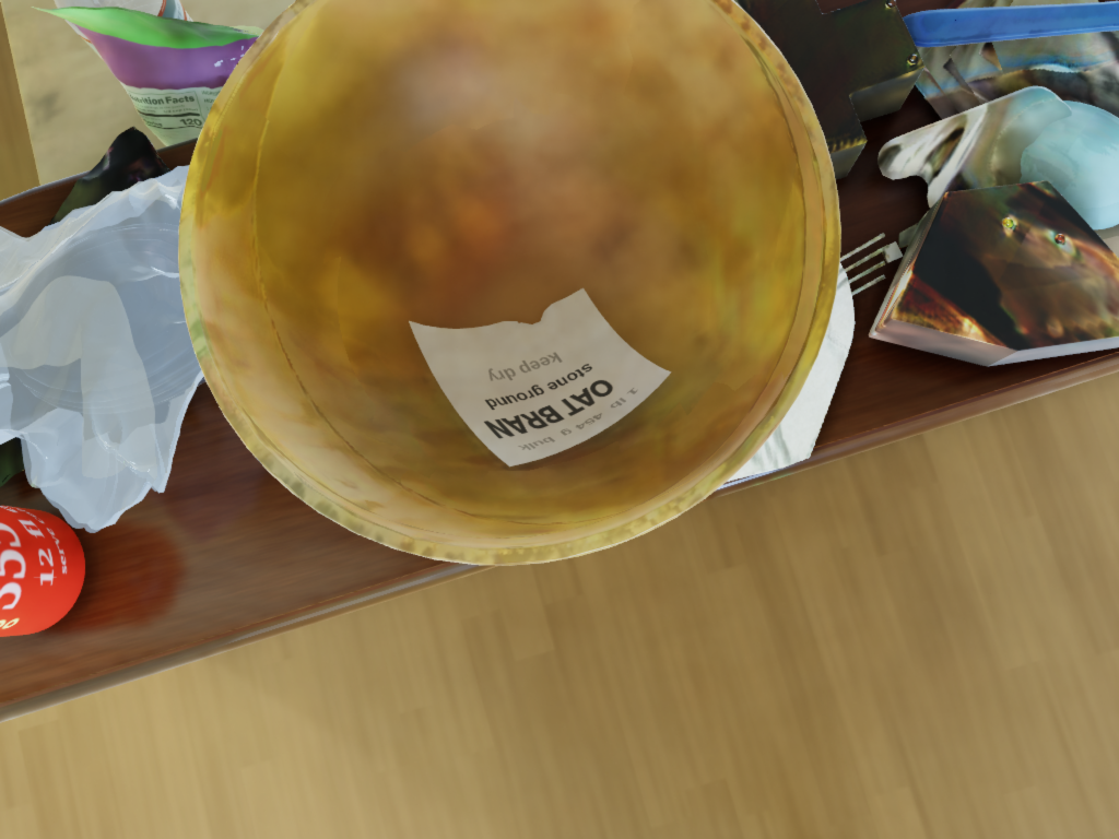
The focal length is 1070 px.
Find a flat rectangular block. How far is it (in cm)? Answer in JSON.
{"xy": [985, 244], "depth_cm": 52.6}
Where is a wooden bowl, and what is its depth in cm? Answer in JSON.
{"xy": [476, 322], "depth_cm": 57.2}
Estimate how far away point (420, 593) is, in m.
1.605
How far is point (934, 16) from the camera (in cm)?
55.6
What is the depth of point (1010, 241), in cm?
52.7
